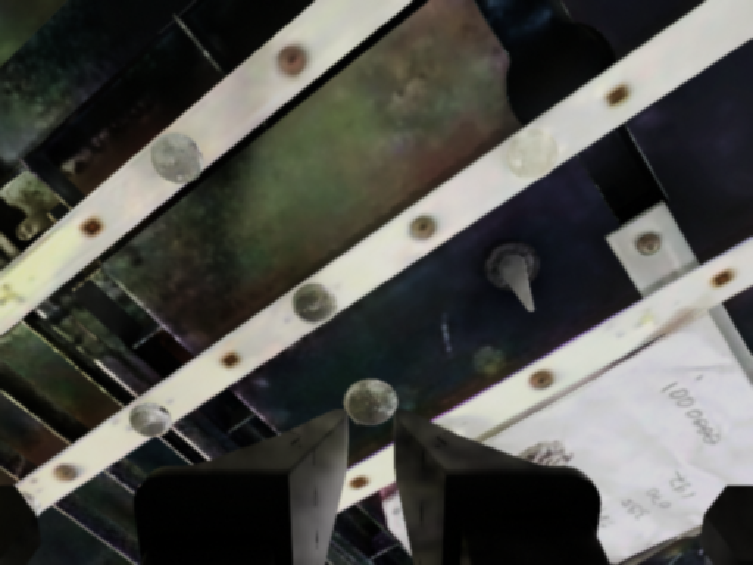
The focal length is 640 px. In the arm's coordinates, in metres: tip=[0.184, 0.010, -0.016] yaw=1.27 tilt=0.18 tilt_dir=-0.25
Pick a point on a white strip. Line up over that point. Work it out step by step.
White strip: pixel (38, 267)
Spot straight below the gripper: (372, 336)
Offset right in the picture ≈ -0.111 m
Offset up in the picture ≈ 0.030 m
Picture right, in the arm's axes = (cos(yaw), sin(yaw)) = (cos(1.27), sin(1.27)) = (0.296, 0.955)
Picture up, in the arm's axes = (-sin(yaw), cos(yaw)) = (-0.955, 0.296)
Move = offset right × picture right + offset up × picture up = -0.111 × (0.296, 0.955) + 0.030 × (-0.955, 0.296) = (-0.062, -0.097) m
New position = tip + move = (0.184, 0.010) + (-0.062, -0.097) = (0.122, -0.087) m
Distance to move = √((-0.062)² + (-0.097)²) = 0.115 m
Lined up to begin with (within 0.02 m)? 0.115 ≥ 0.02, so no
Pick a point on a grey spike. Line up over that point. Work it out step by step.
Grey spike: pixel (509, 262)
Spot straight below the gripper: (372, 336)
Offset right in the picture ≈ 0.047 m
Offset up in the picture ≈ 0.032 m
Picture right, in the arm's axes = (cos(yaw), sin(yaw)) = (cos(1.27), sin(1.27)) = (0.296, 0.955)
Picture up, in the arm's axes = (-sin(yaw), cos(yaw)) = (-0.955, 0.296)
Move = offset right × picture right + offset up × picture up = 0.047 × (0.296, 0.955) + 0.032 × (-0.955, 0.296) = (-0.017, 0.054) m
New position = tip + move = (0.184, 0.010) + (-0.017, 0.054) = (0.167, 0.064) m
Distance to move = √((-0.017)² + 0.054²) = 0.057 m
Lined up to begin with (within 0.02 m)? 0.057 ≥ 0.02, so no
